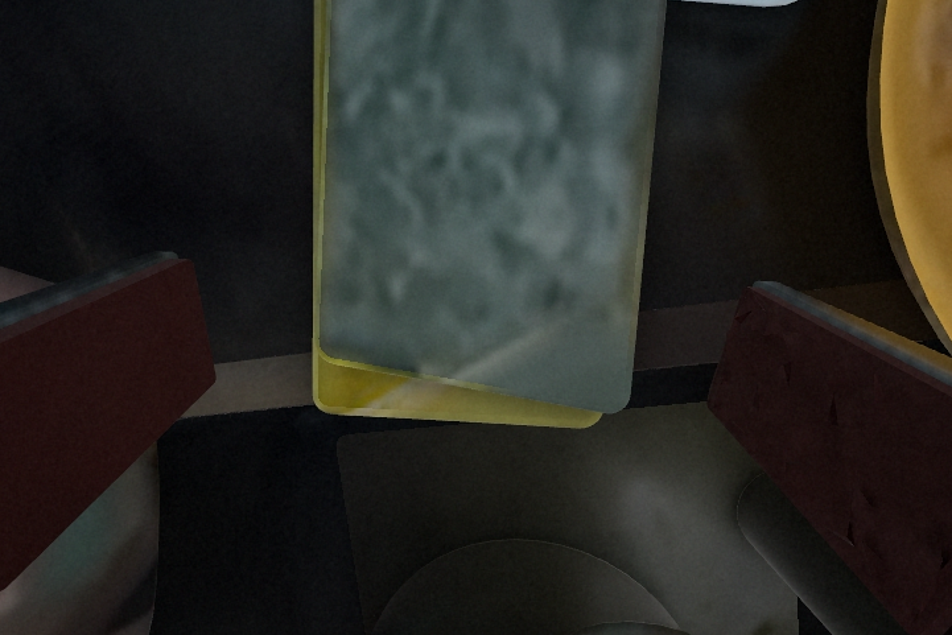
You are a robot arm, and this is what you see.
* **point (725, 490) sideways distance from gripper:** right 0.150m
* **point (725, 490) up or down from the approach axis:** down
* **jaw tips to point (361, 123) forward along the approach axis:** 0.058m
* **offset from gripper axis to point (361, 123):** left 0.025m; up 0.032m
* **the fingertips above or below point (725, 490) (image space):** above
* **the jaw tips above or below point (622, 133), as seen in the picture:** below
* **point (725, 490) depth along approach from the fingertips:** 0.142m
